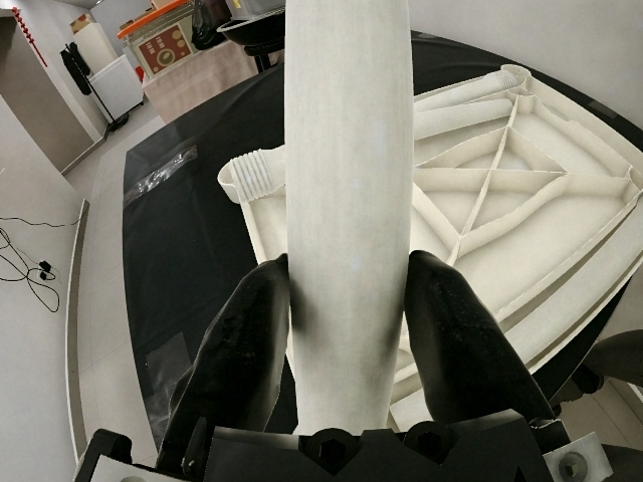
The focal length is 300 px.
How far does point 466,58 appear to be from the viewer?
55.4cm

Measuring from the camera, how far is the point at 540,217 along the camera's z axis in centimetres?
27.8

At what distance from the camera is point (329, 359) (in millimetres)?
86

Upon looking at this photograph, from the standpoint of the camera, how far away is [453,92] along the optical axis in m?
0.389

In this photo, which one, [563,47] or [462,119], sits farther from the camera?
[563,47]

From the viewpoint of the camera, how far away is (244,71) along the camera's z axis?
1438mm

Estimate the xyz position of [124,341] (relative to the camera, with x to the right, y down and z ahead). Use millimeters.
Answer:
(-1011, 517, 1250)

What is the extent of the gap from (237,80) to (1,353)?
1.857 m

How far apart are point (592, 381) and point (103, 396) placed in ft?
6.066

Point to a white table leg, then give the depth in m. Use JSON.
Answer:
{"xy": [333, 223], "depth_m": 0.072}

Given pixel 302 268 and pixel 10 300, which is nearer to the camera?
pixel 302 268

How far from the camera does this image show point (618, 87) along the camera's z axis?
1.060ft

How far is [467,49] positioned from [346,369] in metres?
0.808

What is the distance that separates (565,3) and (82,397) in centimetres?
231.2

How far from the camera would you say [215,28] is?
1175 mm

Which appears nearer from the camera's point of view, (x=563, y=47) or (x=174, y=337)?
(x=174, y=337)

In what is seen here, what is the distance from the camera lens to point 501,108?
1.212ft

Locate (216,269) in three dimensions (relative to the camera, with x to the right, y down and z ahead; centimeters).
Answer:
(-12.7, 3.5, 34.8)
